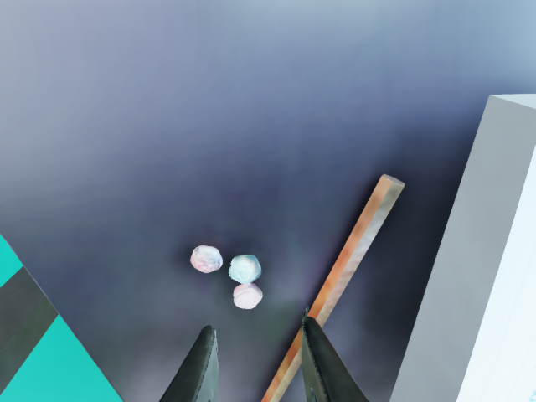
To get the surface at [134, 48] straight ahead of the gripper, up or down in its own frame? up
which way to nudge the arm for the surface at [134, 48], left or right left
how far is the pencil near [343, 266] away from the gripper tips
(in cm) 4
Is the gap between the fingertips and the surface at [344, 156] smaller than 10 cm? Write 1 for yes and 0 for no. 1
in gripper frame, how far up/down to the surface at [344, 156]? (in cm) 6 up
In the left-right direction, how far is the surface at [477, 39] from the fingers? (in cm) 6 to the right
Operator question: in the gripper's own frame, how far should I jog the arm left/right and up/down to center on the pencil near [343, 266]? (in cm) 3 to the right / 2 up
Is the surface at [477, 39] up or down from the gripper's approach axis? up
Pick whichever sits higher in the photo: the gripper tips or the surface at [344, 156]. the surface at [344, 156]
